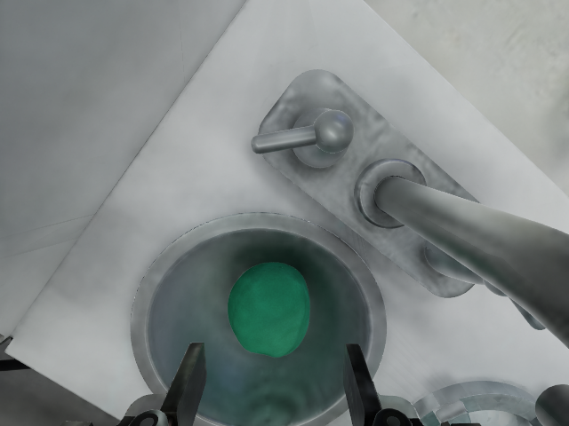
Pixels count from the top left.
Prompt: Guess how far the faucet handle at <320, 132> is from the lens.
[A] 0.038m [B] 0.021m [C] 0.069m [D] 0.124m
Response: [D]

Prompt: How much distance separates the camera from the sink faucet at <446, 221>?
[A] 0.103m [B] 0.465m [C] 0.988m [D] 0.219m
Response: [A]

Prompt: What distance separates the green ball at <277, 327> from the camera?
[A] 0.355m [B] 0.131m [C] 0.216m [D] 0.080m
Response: [C]

